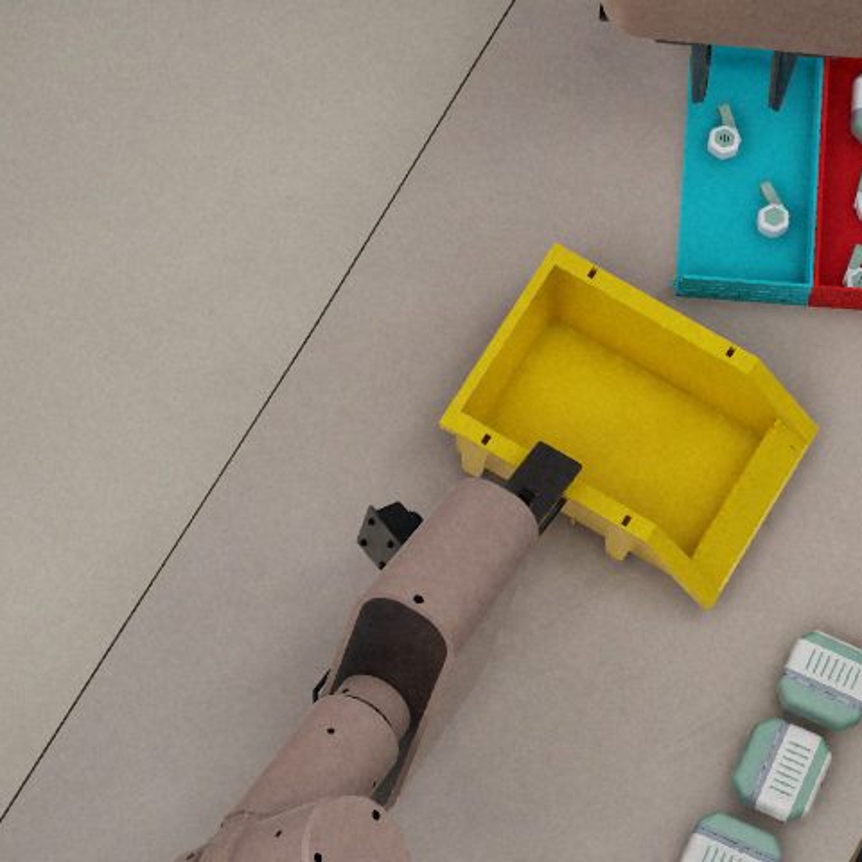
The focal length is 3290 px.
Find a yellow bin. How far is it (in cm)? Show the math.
Location: (681, 491)
Opposite edges: (490, 343), (772, 507)
Size in pixels = sqrt((772 - 490)^2 + (507 - 343)^2) = 326 px
Physical size: about 17.2 cm
Depth = focal length * physical size / size in pixels = 3290 * 17.2 / 326 = 173.6 cm
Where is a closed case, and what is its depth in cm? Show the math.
Location: (835, 667)
Opposite edges: (810, 720), (845, 641)
Size in pixels = sqrt((845 - 810)^2 + (720 - 641)^2) = 86 px
Physical size: about 4.5 cm
Depth = focal length * physical size / size in pixels = 3290 * 4.5 / 86 = 172.2 cm
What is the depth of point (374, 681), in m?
1.530
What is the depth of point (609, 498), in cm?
167.3
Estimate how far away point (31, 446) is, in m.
1.746
